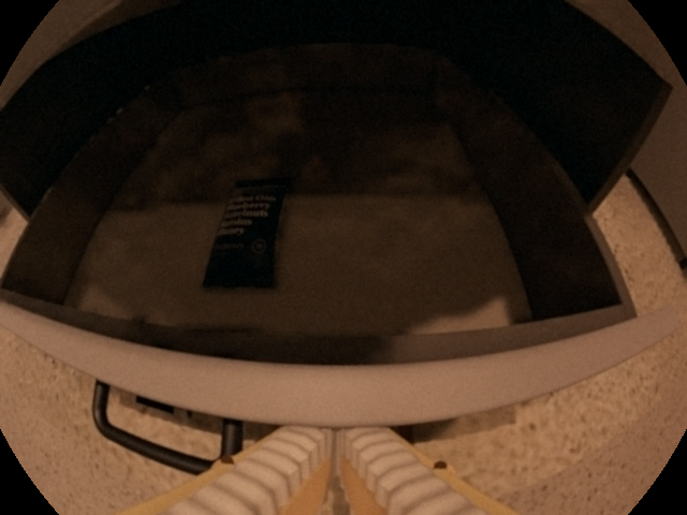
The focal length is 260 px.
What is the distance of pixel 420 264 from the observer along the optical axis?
0.21 m

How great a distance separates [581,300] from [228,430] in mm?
216

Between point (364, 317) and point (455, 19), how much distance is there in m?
0.56

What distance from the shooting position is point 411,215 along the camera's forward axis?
24.1cm

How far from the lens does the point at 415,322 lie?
0.605 feet

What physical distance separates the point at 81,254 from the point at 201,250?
0.20 m

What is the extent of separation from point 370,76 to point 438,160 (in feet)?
0.77

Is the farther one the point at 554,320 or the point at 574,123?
the point at 574,123

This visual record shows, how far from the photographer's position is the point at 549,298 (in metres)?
0.16

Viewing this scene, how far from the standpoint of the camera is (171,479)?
24.2 cm

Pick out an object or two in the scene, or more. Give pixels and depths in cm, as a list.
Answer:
- blueberry fruit bar (254, 212): 22.3 cm
- drawer (384, 265): 21.1 cm

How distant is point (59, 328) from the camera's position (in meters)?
0.07

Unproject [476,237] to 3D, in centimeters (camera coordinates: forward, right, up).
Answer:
(22.7, 12.5, 1.9)

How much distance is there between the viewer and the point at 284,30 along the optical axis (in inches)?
19.09

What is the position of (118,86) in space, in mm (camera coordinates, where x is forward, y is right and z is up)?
(270, -391, 298)

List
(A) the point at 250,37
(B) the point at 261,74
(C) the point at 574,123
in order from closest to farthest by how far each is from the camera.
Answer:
(C) the point at 574,123 < (B) the point at 261,74 < (A) the point at 250,37

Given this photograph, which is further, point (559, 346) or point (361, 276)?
point (361, 276)

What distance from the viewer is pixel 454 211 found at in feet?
0.80
